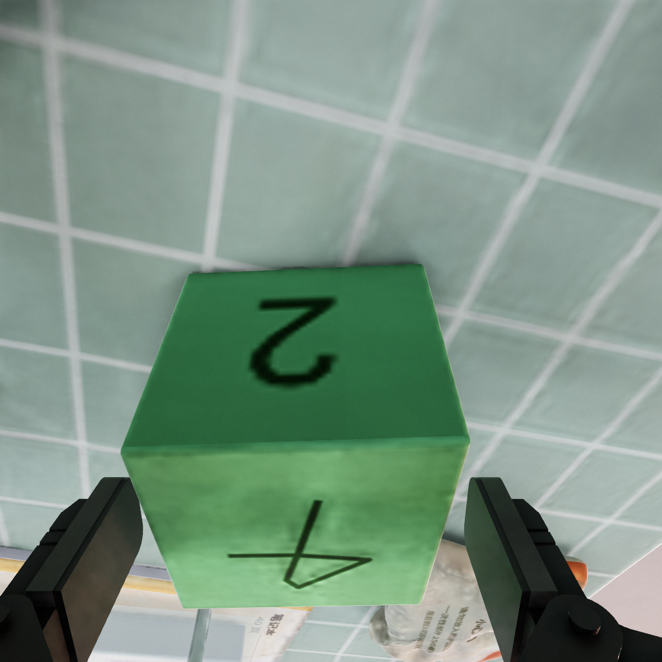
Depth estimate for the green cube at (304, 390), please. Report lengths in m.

Around 0.108m.

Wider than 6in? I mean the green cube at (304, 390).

no

